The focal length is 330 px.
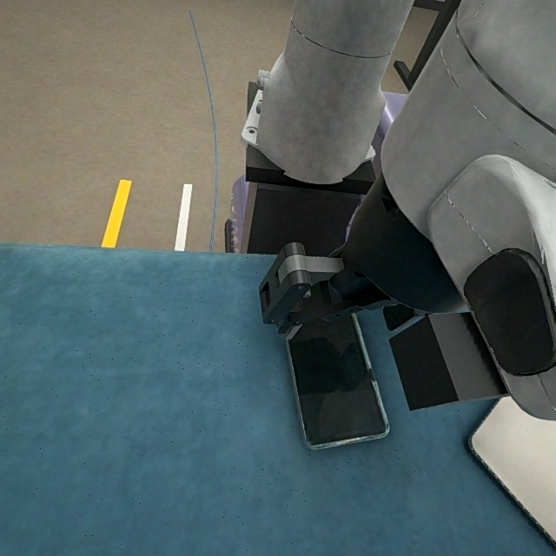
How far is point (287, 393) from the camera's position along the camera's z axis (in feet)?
0.93

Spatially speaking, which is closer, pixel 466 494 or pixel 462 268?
pixel 462 268

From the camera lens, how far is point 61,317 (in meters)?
0.28

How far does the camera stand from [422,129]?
0.10m

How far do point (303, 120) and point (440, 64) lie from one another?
29.4cm

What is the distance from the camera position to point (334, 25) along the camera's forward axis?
0.29 meters

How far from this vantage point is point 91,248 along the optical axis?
32.6cm

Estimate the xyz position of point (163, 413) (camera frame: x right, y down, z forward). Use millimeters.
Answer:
(-89, 105, 258)

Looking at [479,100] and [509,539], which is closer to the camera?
[479,100]

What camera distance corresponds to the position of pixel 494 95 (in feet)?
0.26

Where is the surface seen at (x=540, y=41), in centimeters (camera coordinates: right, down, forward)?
(5.6, -5.0, 7.0)

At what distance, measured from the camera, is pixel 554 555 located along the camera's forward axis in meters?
0.25

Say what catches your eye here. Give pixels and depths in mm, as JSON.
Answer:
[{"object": "black smartphone", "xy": [343, 365], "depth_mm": 296}]

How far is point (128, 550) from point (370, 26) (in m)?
0.44

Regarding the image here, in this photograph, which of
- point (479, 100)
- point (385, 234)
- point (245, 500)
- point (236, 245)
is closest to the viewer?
point (479, 100)

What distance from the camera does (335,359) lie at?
29.8cm

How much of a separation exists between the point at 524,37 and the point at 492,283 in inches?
2.28

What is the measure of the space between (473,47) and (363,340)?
0.26m
